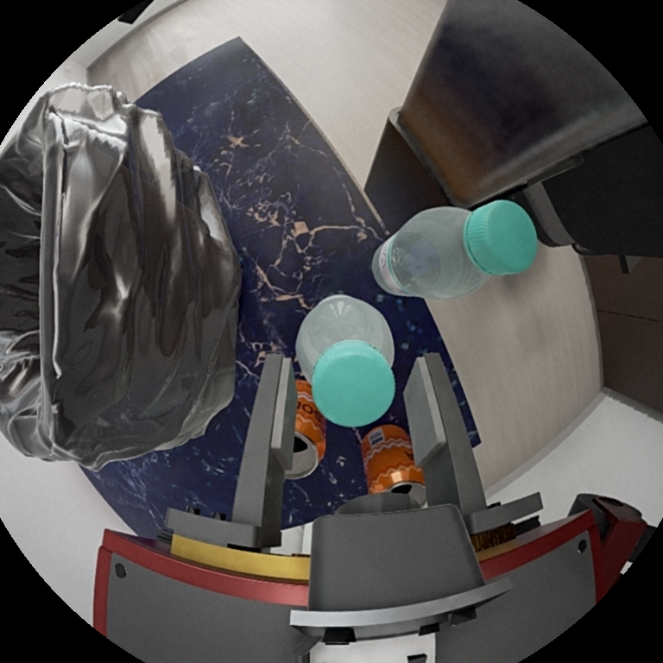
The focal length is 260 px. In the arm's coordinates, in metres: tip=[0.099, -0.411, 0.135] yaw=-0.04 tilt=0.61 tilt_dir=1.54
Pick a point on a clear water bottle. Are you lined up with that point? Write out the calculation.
Clear water bottle: pixel (438, 234)
Going straight down, the gripper lands at: (339, 320)
Gap right in the picture ≈ 0.047 m
Gap up in the picture ≈ 0.067 m
Picture right, in the arm's axes = (cos(yaw), sin(yaw)) = (cos(-0.04), sin(-0.04)) = (0.999, -0.040)
Picture up, in the arm's axes = (-sin(yaw), cos(yaw)) = (0.040, 0.999)
Move = gap right * picture right + gap up * picture up = 0.047 * (0.999, -0.040) + 0.067 * (0.040, 0.999) = (0.050, 0.065) m
Goal = tip + move = (0.099, -0.411) + (0.050, 0.065) = (0.149, -0.346) m
Distance to move = sqrt(0.050^2 + 0.065^2) = 0.082 m
Lined up (within 0.02 m)? 0.082 >= 0.02, so no
